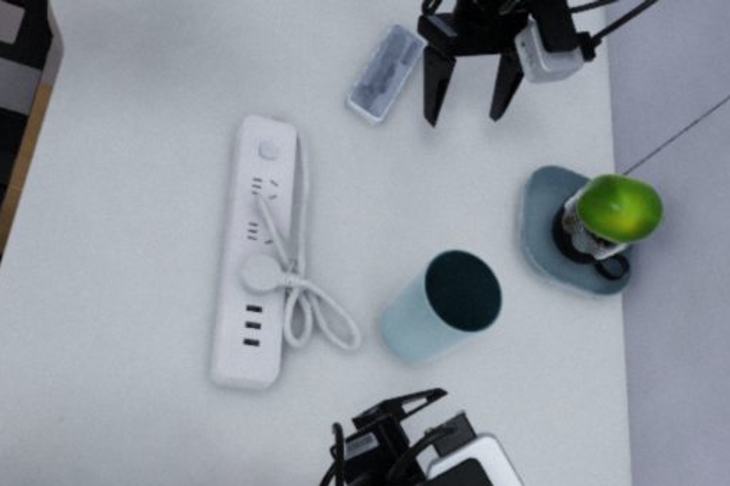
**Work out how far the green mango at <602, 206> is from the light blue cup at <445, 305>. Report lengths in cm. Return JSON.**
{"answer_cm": 17.7}

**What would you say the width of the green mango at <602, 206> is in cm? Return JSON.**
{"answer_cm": 8.0}

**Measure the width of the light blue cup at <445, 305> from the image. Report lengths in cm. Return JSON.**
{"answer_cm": 6.9}

